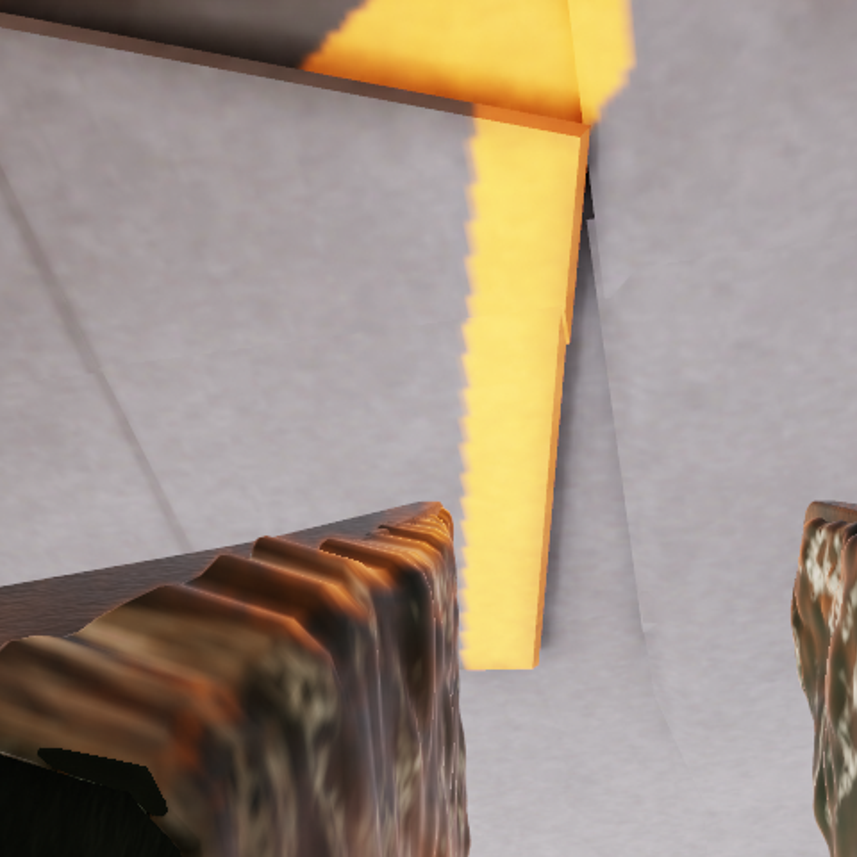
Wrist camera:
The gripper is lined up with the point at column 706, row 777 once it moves 2.7 cm to the right and 9.2 cm down.
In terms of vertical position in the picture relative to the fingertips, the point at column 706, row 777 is further down.
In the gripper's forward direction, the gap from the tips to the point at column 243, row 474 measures 4.8 cm.
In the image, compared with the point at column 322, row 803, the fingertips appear higher.
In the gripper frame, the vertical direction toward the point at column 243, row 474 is down.
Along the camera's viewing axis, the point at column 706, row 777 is 18.2 cm out.
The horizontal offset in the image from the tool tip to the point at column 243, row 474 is 5.6 cm to the left.
